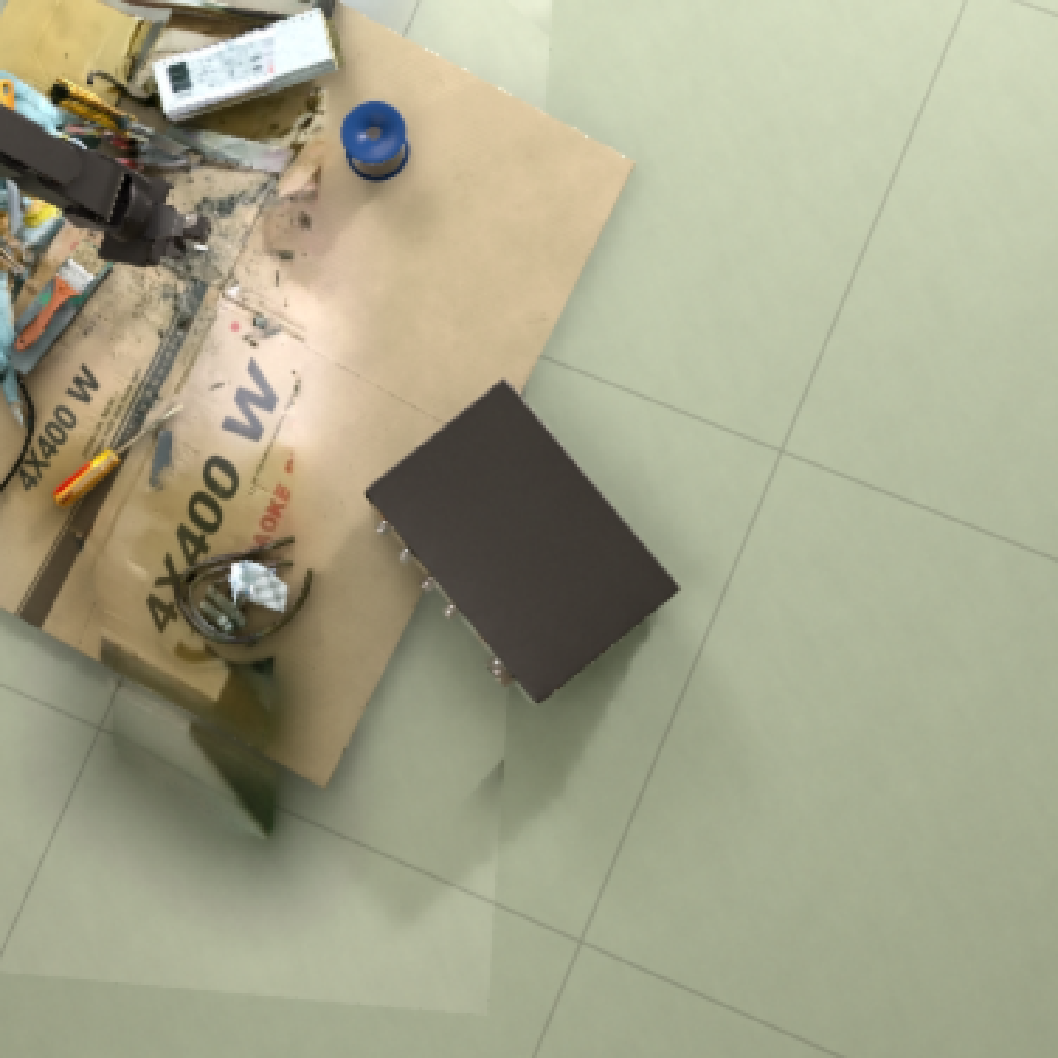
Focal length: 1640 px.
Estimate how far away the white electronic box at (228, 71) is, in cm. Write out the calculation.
Physical size ≈ 24.0 cm
Endpoints: (146, 99), (337, 36)
Apparent size = √((337 − 146)² + (99 − 36)²) = 201 px
Depth = focal length × physical size ÷ apparent size = 1640 × 24.0 ÷ 201 = 195.8 cm
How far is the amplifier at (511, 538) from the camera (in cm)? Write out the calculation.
Physical size ≈ 29.9 cm
Endpoints: (430, 438), (604, 652)
Apparent size = √((604 − 430)² + (652 − 438)²) = 276 px
Depth = focal length × physical size ÷ apparent size = 1640 × 29.9 ÷ 276 = 177.7 cm
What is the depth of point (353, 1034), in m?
1.83
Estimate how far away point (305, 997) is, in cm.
184.5
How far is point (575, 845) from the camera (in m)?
1.84
